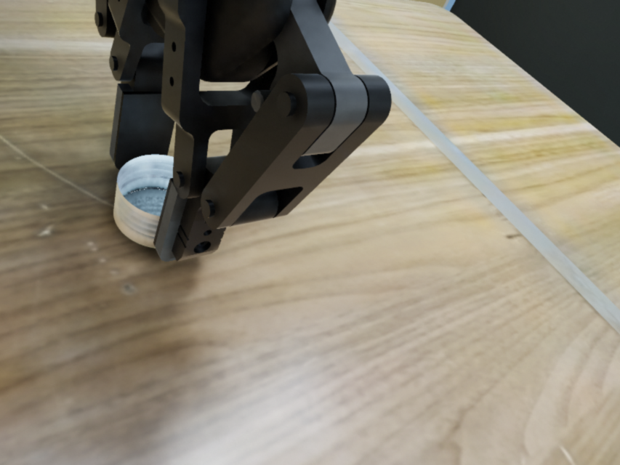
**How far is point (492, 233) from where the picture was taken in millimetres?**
Around 285 mm

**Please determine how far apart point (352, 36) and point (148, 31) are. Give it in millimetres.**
Around 282 mm

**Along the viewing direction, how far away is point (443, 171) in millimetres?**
Around 313 mm

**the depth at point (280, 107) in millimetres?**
Around 103 mm

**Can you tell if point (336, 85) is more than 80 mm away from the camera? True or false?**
True

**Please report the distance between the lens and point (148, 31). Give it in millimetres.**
Around 161 mm

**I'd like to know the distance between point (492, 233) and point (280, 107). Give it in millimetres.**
Around 213 mm

